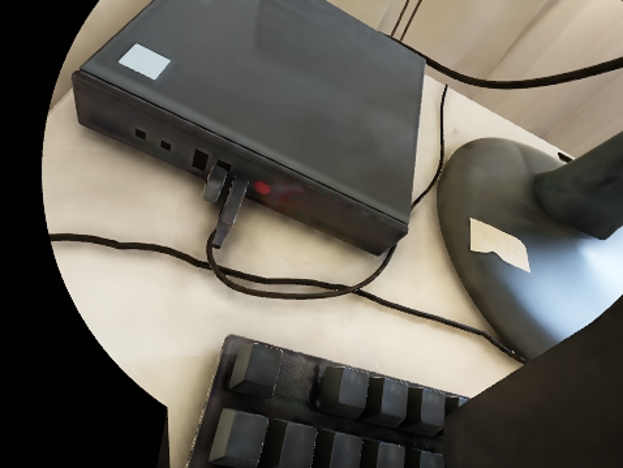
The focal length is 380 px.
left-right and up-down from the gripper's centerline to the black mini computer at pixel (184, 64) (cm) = left 6.8, up 13.2
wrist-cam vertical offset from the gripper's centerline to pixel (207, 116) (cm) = up 10.2
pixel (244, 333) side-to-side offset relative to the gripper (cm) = left 3.3
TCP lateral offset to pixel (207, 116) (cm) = left 5.3
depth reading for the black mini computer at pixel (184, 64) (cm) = 19.9
